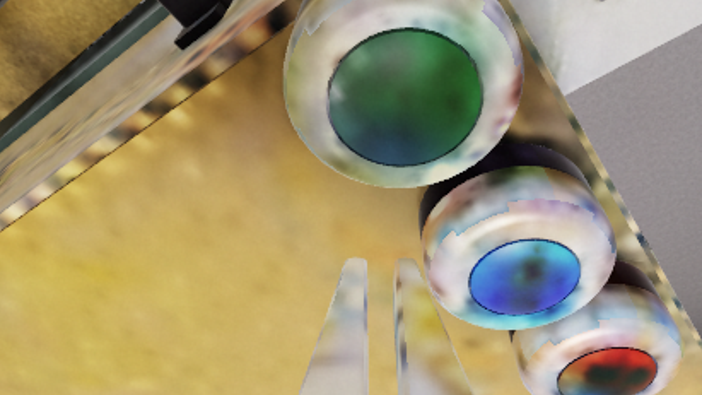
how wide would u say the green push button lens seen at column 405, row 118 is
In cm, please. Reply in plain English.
A gripper closing on the green push button lens seen at column 405, row 118 needs an opening of about 4.2 centimeters.
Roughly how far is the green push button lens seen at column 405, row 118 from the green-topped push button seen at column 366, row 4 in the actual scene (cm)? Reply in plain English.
The distance separating the green push button lens seen at column 405, row 118 and the green-topped push button seen at column 366, row 4 is roughly 3.4 centimeters.
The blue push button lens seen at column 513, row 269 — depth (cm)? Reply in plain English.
From where the picture was taken, the blue push button lens seen at column 513, row 269 is about 19.0 centimeters away.
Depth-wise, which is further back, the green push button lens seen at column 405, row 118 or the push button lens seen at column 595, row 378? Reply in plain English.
Of the green push button lens seen at column 405, row 118 and the push button lens seen at column 595, row 378, the more remote from the camera is the push button lens.
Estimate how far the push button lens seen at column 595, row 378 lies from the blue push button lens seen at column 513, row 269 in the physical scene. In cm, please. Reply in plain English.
The 3D distance between the blue push button lens seen at column 513, row 269 and the push button lens seen at column 595, row 378 comes to 8.1 centimeters.
